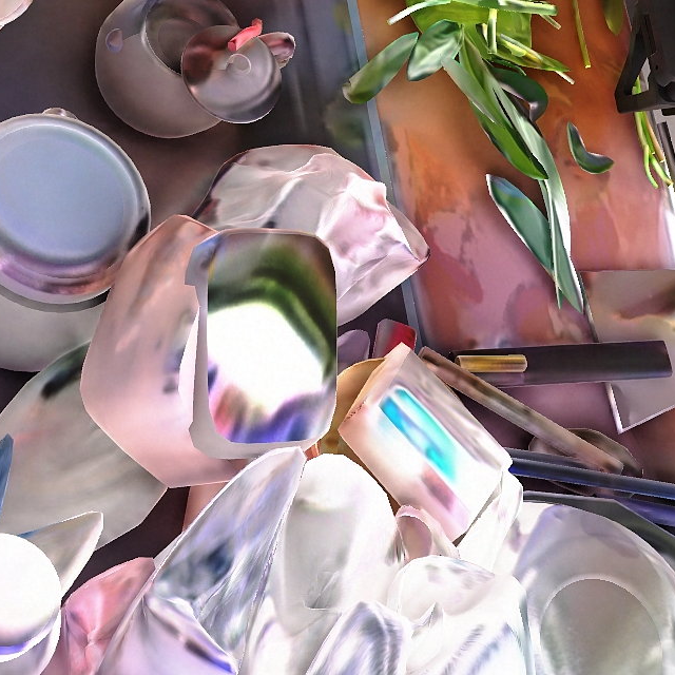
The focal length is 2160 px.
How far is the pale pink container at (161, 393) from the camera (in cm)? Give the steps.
True size ≈ 12.0 cm
Opposite edges: (137, 241), (177, 487)
Size in the image = √((177 - 137)² + (487 - 241)²) = 249 px
Distance from the camera = focal length · true size / size in the image = 2160 · 12.0 / 249 = 104.1 cm
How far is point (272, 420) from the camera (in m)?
1.023
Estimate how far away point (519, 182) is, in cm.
127.6
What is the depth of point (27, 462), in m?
1.038
